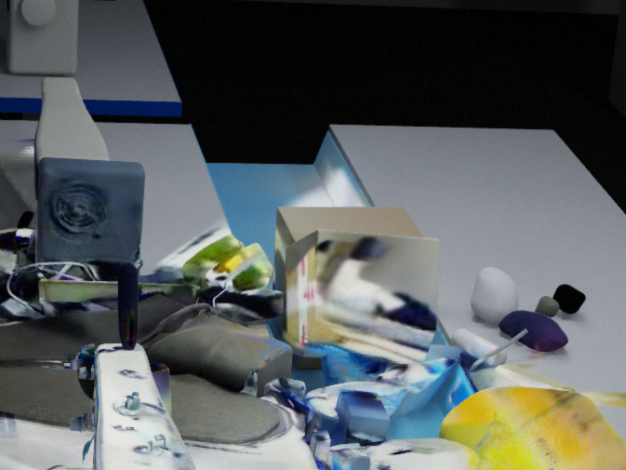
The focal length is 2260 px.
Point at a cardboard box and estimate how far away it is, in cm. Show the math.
Location: (330, 283)
Endpoints: (284, 291), (437, 301)
Size in the image = sqrt((437 - 284)^2 + (301 - 291)^2) = 153 px
Real size: about 28.4 cm
Depth = focal length * real size / size in the image = 2260 * 28.4 / 153 = 419.5 cm
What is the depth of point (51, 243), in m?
4.200
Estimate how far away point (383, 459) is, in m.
3.663
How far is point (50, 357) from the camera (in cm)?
386.0
